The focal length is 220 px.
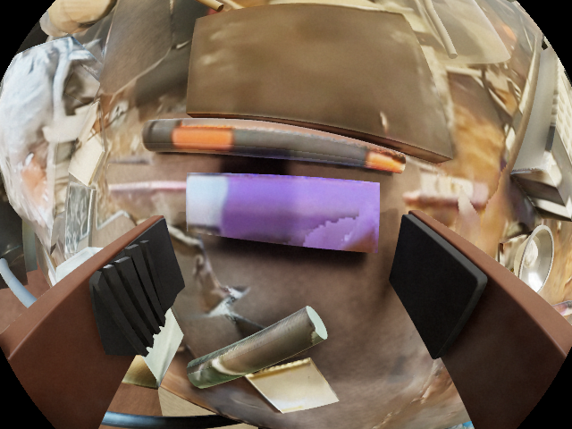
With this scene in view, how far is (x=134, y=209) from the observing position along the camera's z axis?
8.9 centimetres

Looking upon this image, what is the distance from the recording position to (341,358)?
80 mm

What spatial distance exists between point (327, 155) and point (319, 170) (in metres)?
0.011

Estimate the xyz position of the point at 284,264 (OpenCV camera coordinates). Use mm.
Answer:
(-1, 19, 81)

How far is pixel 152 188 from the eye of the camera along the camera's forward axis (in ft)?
0.284

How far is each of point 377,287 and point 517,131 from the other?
4.47 inches

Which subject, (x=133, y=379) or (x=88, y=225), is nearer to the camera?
(x=133, y=379)

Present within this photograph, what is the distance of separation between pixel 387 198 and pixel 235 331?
84mm

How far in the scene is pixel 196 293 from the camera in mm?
87

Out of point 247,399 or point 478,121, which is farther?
point 247,399

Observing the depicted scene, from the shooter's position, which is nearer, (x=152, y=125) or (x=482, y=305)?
(x=482, y=305)

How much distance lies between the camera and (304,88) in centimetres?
6.4

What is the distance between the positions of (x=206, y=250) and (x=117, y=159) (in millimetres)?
73

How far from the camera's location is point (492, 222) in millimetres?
67

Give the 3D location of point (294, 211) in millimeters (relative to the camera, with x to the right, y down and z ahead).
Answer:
(3, -1, 68)

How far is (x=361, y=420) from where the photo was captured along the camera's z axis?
0.081 meters

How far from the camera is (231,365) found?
0.231 ft
